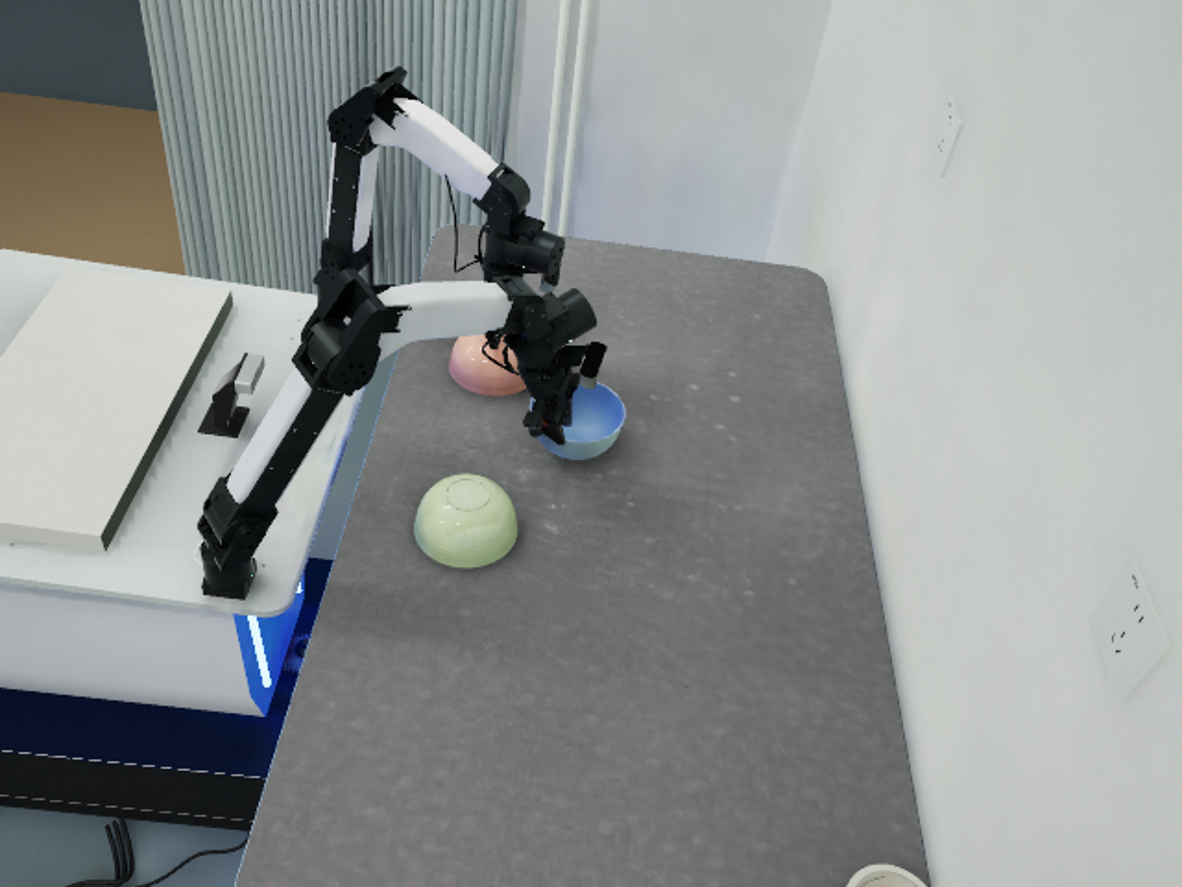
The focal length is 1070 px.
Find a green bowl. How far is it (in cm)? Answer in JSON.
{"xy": [451, 533], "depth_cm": 146.1}
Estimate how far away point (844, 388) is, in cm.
189.4
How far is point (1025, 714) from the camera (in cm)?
105.2
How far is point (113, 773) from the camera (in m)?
1.881
